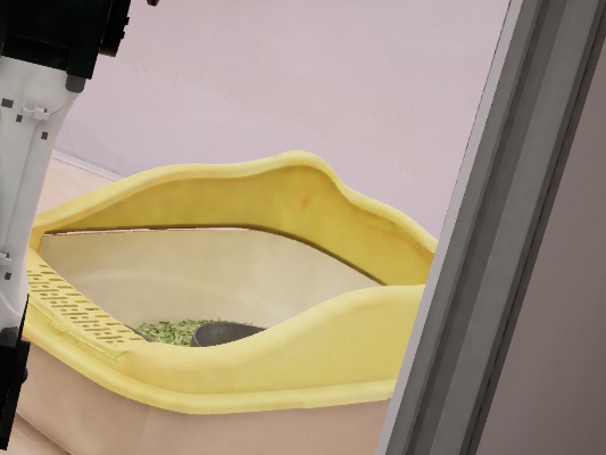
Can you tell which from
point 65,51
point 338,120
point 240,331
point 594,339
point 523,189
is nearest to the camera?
point 523,189

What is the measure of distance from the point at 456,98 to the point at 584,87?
1.12 metres

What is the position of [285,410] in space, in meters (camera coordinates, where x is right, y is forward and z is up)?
(-0.012, 1.923, -0.126)

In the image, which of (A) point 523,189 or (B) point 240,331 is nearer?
(A) point 523,189

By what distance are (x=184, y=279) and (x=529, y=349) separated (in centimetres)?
62.5

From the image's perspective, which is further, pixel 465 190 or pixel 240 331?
pixel 240 331

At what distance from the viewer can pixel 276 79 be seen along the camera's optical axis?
2451 mm

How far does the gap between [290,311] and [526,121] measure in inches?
37.53

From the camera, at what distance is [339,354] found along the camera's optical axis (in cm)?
193.8

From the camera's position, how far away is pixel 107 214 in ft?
6.92

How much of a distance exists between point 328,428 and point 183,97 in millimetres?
598

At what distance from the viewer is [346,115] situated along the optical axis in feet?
7.99

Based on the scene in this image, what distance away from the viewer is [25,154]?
1.62m

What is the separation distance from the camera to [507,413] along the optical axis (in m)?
1.60

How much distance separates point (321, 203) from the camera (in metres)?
2.19

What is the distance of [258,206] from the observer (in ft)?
7.21

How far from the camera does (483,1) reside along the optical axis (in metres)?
2.37

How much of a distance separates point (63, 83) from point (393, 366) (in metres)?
0.47

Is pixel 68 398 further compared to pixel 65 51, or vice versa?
pixel 68 398

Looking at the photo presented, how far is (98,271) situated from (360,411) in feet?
0.86

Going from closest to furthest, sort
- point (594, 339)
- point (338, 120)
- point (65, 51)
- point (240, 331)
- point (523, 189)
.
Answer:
point (523, 189) < point (65, 51) < point (594, 339) < point (240, 331) < point (338, 120)

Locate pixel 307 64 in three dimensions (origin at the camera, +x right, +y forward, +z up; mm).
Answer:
(4, 2437, 143)

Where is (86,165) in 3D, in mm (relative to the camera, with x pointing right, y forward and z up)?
(-195, 2511, 56)
